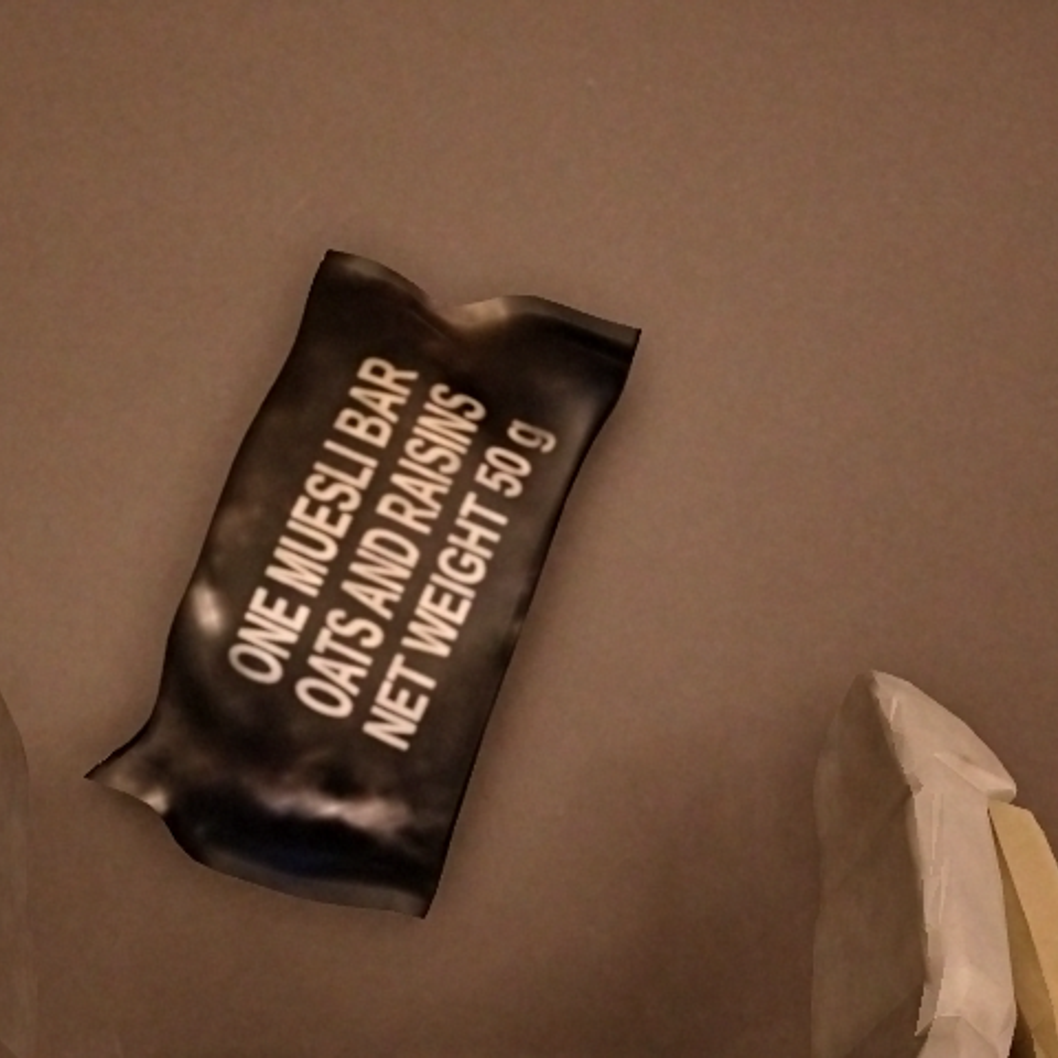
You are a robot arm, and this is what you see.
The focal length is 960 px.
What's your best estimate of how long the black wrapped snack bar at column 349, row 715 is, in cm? 11.4 cm.
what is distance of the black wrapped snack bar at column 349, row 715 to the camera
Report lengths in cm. The depth is 16.5 cm.
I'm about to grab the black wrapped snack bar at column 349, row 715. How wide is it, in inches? Best guess: 2.3 in.
